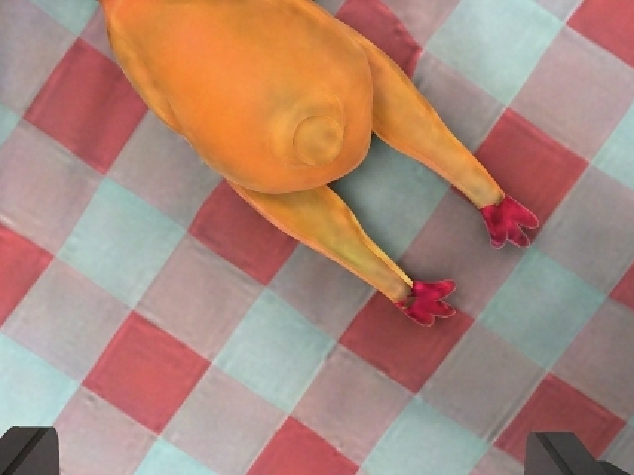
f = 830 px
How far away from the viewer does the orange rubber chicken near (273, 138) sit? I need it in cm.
28.2cm
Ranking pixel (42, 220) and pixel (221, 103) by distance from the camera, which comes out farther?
pixel (42, 220)
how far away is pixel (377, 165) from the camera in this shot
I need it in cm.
34.4cm
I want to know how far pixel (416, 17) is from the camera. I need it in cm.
33.4cm
